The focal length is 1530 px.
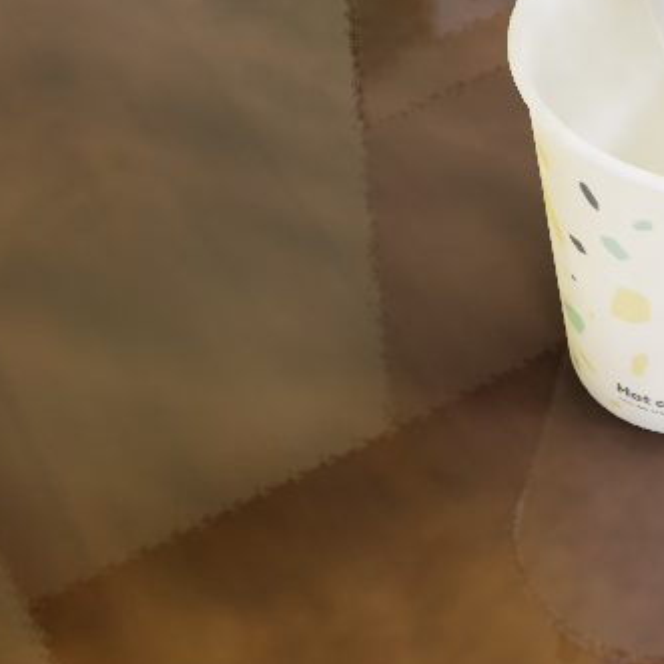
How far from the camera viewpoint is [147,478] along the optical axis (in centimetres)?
39.6

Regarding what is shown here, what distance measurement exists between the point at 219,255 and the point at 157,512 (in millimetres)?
81

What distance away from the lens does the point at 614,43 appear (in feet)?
1.187

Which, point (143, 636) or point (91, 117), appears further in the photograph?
point (91, 117)

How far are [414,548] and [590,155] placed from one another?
122 millimetres

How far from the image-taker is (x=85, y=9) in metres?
0.500

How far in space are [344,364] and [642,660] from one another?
0.361ft

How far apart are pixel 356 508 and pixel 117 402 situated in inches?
2.82

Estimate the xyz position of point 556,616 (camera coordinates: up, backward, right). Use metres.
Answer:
(-0.067, -0.364, 0.053)

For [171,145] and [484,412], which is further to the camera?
[171,145]

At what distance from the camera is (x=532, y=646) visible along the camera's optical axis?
1.184 ft

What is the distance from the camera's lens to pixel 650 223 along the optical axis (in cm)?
31.0

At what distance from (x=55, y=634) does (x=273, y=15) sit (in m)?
0.214

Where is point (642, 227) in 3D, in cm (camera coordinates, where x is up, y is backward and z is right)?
(2.1, -31.3, 6.4)

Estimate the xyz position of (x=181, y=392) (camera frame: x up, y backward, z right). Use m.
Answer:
(-0.016, -0.410, -0.040)

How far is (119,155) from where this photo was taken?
1.513ft

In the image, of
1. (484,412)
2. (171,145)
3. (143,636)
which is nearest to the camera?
(143,636)

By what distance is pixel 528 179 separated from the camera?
442 mm

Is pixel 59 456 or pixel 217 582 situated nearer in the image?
pixel 217 582

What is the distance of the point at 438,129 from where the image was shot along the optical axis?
0.456m

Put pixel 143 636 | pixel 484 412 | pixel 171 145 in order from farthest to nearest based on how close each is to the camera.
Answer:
pixel 171 145 > pixel 484 412 > pixel 143 636

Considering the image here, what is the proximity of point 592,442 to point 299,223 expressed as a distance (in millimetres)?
108

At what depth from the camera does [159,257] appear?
1.435 feet
